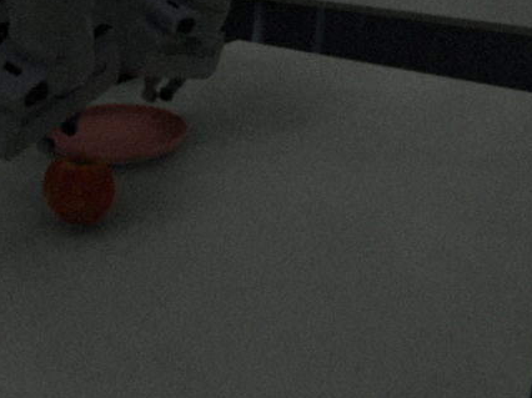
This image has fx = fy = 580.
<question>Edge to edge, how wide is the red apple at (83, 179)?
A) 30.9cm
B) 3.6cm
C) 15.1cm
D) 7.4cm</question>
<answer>D</answer>
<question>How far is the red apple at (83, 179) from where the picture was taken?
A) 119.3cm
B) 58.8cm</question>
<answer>B</answer>
